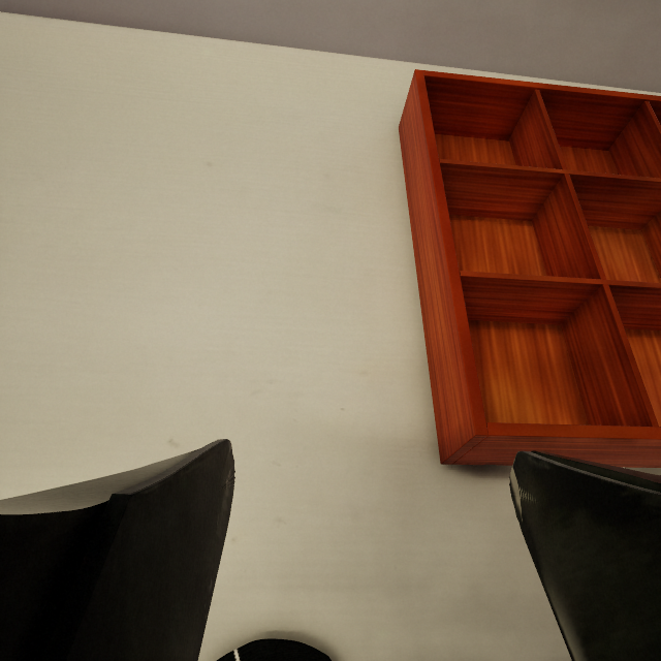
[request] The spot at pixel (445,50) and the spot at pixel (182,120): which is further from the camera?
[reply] The spot at pixel (445,50)
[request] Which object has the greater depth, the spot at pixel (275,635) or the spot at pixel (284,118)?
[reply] The spot at pixel (284,118)
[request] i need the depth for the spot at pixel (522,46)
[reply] 444mm
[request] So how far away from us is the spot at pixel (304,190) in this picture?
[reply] 351mm
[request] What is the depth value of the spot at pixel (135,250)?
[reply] 309mm
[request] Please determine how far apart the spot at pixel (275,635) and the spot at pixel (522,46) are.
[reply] 480mm
